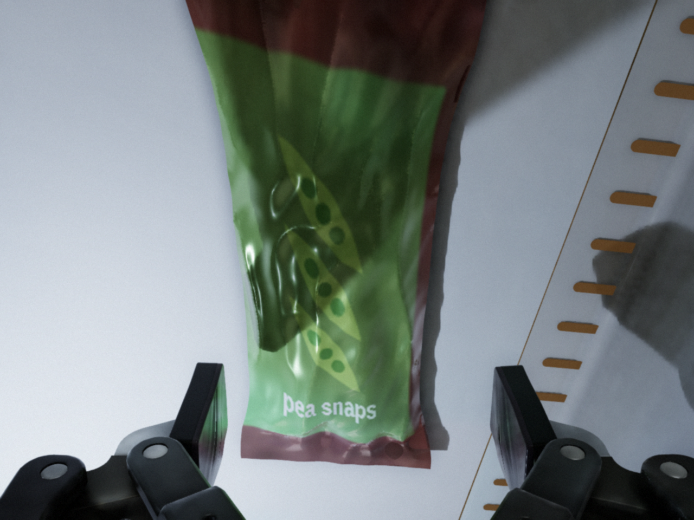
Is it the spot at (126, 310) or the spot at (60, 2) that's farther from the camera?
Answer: The spot at (126, 310)
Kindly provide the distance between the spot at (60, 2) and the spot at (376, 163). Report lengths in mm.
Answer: About 80 mm
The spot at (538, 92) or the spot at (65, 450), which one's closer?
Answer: The spot at (538, 92)
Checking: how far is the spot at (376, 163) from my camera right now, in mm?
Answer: About 165 mm
